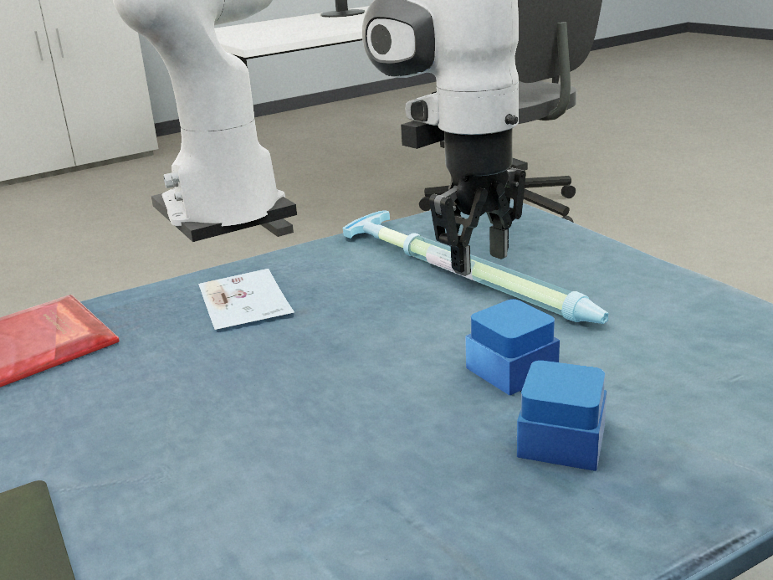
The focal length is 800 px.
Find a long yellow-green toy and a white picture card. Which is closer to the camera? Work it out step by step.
Long yellow-green toy: at (560, 300), depth ≈ 85.5 cm
White picture card: at (242, 307), depth ≈ 94.7 cm
Depths: 85.5 < 94.7
Answer: long yellow-green toy
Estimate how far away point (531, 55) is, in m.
2.700
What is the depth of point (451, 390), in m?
0.756
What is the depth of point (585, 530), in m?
0.577
